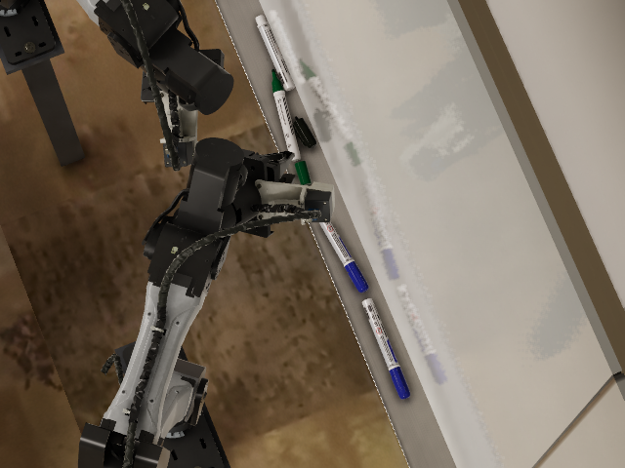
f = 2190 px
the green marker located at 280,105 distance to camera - 10 feet
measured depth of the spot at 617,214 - 5 feet
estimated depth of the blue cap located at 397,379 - 9 feet
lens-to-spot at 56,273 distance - 12 feet
